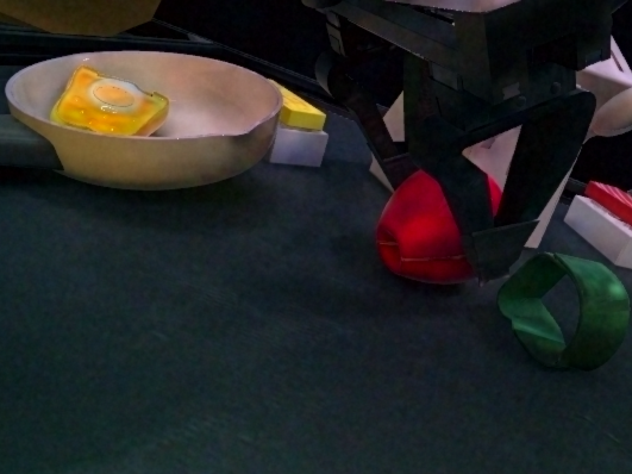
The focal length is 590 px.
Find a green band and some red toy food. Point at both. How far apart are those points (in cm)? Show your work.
Green band: pixel (548, 344), depth ≈ 23.5 cm
Red toy food: pixel (388, 250), depth ≈ 25.2 cm
Difference in the image plane ≈ 7.3 cm
Depth difference = 25.2 − 23.5 = 1.7 cm
Straight-line distance = √(difference in the image plane² + depth difference²) = √(7.3² + 1.7²) = 7.5 cm
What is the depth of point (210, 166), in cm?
23.9
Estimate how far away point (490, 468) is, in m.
0.16
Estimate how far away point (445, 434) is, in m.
0.17
